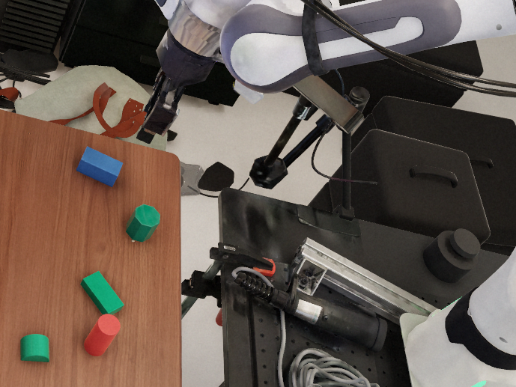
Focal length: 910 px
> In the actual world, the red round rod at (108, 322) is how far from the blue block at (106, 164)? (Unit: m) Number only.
0.29
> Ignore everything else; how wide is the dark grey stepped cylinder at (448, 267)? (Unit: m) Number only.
0.10
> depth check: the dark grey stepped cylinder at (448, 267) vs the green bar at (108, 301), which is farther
dark grey stepped cylinder
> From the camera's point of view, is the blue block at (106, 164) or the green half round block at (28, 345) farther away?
blue block
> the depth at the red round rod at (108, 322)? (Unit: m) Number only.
1.14
